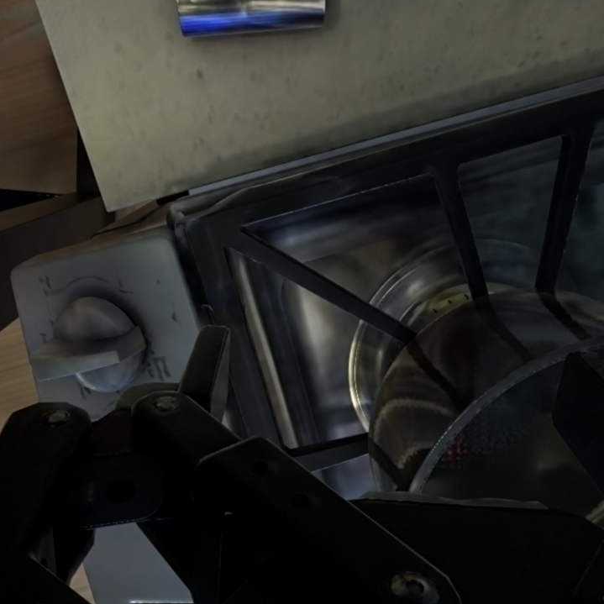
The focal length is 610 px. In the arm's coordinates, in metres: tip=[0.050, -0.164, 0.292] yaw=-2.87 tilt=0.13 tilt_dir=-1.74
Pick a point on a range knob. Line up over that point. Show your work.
Range knob: at (111, 334)
Where the gripper would land: (314, 238)
Gap right in the image ≈ -0.107 m
Gap up in the image ≈ -0.046 m
Image right, in the arm's axes = (cos(yaw), sin(yaw)) = (cos(-2.87), sin(-2.87)) = (-0.963, -0.268)
Image up, in the arm's axes = (-sin(yaw), cos(yaw)) = (0.268, -0.963)
Move = gap right × image right + gap up × image up = -0.107 × (-0.963, -0.268) + (-0.046) × (0.268, -0.963) = (0.091, 0.073) m
Target = tip + move = (0.050, -0.164) + (0.091, 0.073) = (0.141, -0.091) m
Distance to move = √(0.091² + 0.073²) = 0.117 m
Already lined up (within 0.02 m)? 0.117 ≥ 0.02, so no
